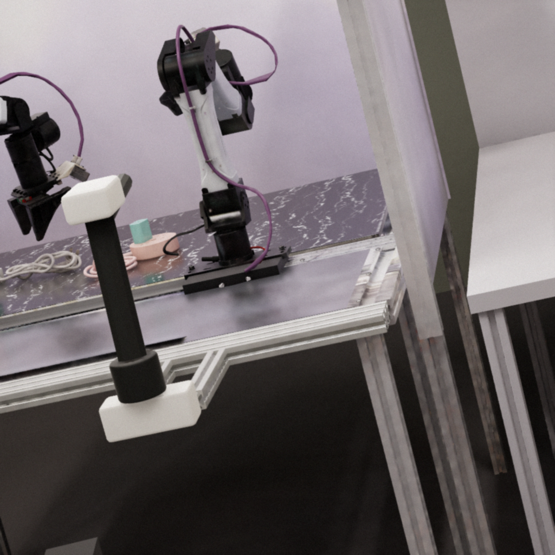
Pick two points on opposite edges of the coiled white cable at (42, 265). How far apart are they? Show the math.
True size: about 16.5 cm
Edges: (6, 274), (80, 257)
Size in the image = sqrt((80 - 6)^2 + (274 - 257)^2) = 76 px
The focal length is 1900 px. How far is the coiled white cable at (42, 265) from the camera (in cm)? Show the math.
Distance = focal length * true size / size in the image = 1900 * 16.5 / 76 = 412.5 cm
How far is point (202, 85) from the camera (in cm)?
344.5
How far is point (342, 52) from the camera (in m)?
4.256
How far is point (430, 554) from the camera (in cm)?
308.7
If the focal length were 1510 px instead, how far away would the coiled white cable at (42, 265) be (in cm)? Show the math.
Distance = focal length * true size / size in the image = 1510 * 16.5 / 76 = 327.8 cm
